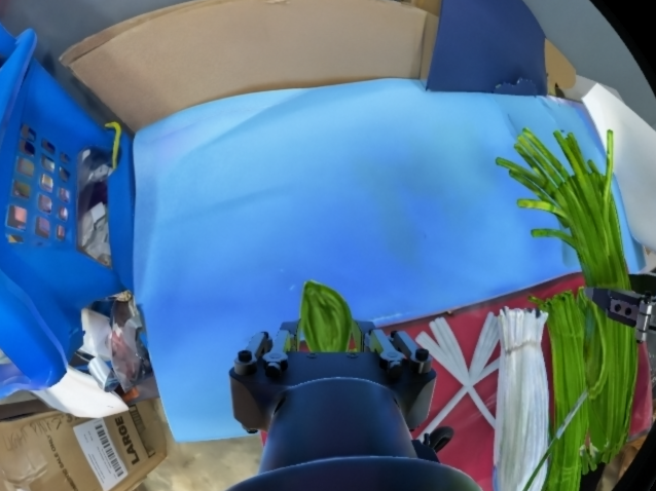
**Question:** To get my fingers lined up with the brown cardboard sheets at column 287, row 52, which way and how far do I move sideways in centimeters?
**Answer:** left 4.1 centimeters

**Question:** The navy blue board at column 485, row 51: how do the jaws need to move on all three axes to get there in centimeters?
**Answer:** right 24.3 centimeters / up 35.3 centimeters / forward 9.2 centimeters

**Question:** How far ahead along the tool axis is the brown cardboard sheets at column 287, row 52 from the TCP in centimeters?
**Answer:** 8.1 centimeters

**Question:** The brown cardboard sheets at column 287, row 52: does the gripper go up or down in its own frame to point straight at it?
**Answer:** up

